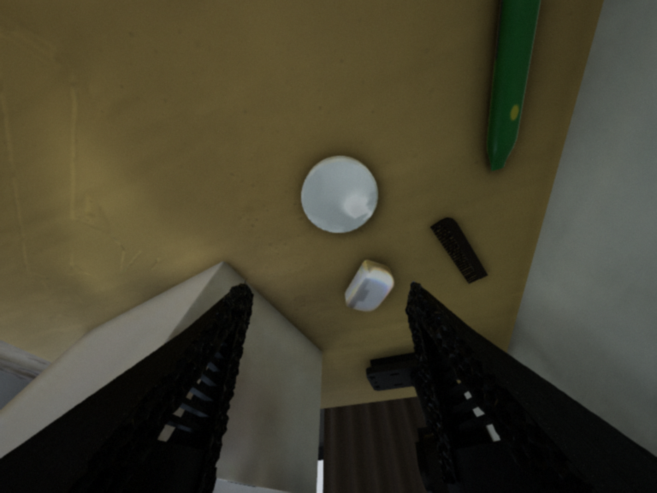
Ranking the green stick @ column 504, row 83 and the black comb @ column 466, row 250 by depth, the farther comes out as the black comb.
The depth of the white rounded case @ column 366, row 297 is 212 millimeters.
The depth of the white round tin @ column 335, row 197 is 160 millimeters.
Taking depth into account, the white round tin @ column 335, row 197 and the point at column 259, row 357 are 181 millimeters apart.
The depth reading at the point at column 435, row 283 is 235 millimeters.
